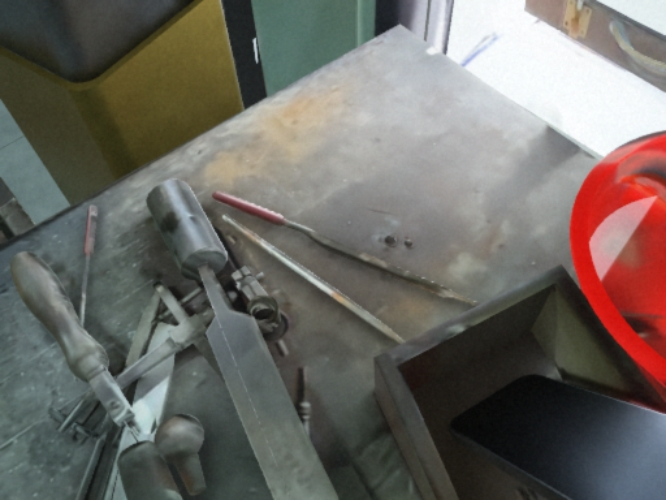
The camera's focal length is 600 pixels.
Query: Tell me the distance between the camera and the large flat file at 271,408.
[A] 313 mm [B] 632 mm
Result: [A]
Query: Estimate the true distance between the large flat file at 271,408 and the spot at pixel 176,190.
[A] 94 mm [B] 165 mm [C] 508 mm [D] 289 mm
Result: [B]
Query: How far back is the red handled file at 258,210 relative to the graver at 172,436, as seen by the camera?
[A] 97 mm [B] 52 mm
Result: [A]
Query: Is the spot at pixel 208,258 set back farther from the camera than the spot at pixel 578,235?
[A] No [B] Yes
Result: [B]
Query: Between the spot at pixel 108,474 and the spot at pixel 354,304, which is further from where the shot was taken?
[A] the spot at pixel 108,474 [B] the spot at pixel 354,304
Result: [B]
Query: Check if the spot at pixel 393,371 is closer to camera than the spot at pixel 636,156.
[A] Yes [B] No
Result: [A]
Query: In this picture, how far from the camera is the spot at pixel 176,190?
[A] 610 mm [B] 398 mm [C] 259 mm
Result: [B]
